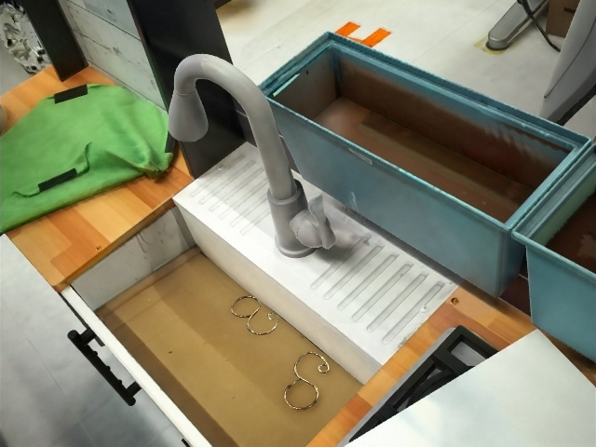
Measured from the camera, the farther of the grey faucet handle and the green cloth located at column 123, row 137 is the green cloth.
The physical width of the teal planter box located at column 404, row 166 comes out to 14.2 centimetres.
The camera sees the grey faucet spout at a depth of 55.2 centimetres.
